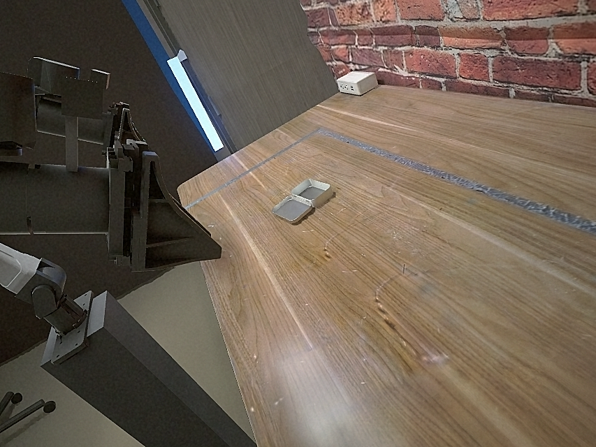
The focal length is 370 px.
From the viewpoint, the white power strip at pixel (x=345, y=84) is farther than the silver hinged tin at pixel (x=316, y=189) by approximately 16.2 inches.
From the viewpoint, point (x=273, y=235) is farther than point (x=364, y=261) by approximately 6.7 inches.
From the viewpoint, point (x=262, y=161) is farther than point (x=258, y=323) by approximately 20.9 inches.
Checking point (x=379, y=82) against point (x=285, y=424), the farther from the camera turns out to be point (x=379, y=82).
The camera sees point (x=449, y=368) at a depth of 15.9 inches.
